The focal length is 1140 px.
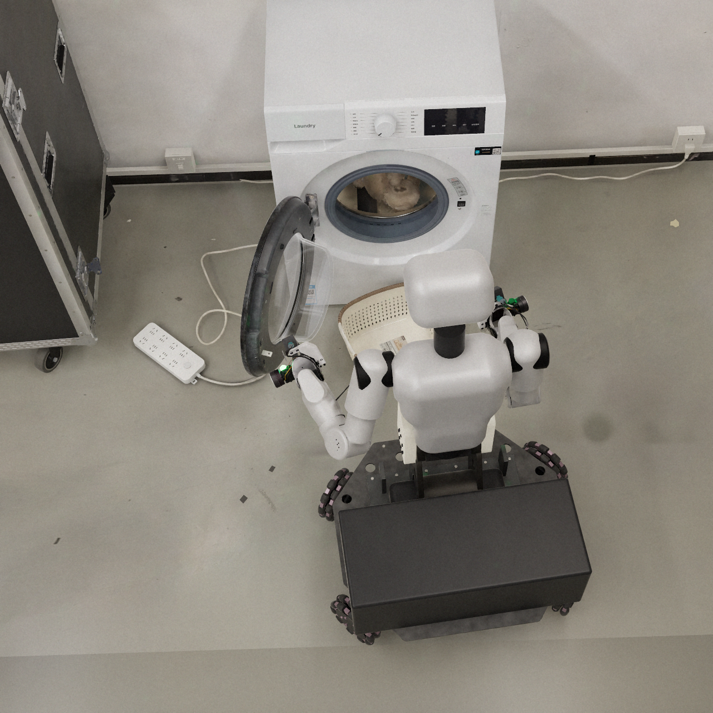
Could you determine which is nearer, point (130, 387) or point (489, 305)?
point (489, 305)

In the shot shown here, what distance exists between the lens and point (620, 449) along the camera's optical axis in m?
3.235

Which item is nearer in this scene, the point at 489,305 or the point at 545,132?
the point at 489,305

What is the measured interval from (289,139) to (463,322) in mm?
824

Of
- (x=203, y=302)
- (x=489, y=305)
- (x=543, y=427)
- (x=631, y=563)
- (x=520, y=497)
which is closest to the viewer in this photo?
(x=489, y=305)

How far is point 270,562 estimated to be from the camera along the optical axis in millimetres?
3097

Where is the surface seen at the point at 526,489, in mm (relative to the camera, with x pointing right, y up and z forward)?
(413, -325, 2777)

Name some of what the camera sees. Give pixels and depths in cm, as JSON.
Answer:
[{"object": "white power strip", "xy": [181, 369], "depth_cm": 339.0}, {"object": "washer drawer", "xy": [318, 123], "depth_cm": 282.9}, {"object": "open washing machine door", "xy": [276, 291], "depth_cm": 284.7}, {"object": "white power cable", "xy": [210, 284], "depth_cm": 355.4}]

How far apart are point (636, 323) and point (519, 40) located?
2.981 feet

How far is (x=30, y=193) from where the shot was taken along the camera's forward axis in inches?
108.21

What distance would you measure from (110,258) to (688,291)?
1.813 metres

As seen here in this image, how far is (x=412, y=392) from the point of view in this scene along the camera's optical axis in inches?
95.86

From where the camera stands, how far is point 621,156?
3733mm

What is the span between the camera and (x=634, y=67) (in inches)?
134.37

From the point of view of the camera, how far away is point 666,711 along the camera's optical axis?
2857mm

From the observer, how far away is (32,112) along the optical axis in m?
2.820

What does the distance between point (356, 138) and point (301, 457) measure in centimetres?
93.6

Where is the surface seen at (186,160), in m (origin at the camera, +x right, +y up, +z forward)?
(-0.546, 0.630, 3.671)
